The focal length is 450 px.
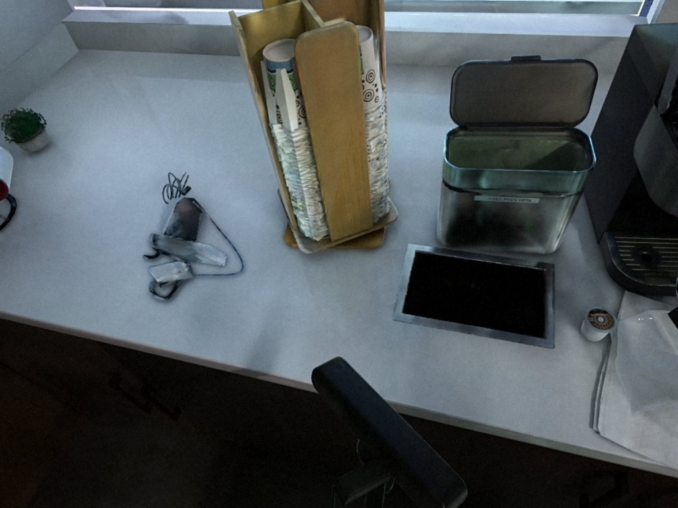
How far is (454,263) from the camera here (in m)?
0.941

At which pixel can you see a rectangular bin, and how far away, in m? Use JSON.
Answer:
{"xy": [502, 127], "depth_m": 0.814}

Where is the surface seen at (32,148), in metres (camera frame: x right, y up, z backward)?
(-0.877, 0.302, -1.295)

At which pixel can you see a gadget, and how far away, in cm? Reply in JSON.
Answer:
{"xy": [181, 231], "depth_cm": 100.5}

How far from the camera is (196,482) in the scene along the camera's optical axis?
1.538 m

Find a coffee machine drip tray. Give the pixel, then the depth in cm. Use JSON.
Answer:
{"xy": [637, 252], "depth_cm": 83.2}

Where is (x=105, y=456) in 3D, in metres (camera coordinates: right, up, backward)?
(-0.839, -0.729, -1.626)

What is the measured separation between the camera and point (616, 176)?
82.9 cm

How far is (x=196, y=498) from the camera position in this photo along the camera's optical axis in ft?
4.946

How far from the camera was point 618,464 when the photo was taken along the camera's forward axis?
729 mm

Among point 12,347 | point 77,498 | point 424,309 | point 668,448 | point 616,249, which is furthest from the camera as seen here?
point 77,498

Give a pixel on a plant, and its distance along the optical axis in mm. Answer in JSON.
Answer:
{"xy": [29, 135], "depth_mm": 1261}

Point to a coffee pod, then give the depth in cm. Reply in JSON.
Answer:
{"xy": [594, 329], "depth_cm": 74.8}

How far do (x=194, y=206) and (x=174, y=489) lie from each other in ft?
3.460

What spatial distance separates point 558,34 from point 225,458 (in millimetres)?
1668

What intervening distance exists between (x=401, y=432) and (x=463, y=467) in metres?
0.708

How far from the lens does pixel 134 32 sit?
157.0 centimetres

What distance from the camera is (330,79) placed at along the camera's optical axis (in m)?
0.665

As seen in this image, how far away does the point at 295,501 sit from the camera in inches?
57.83

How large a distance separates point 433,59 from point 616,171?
71.0cm

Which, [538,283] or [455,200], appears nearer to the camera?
[455,200]

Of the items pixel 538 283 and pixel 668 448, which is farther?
pixel 538 283
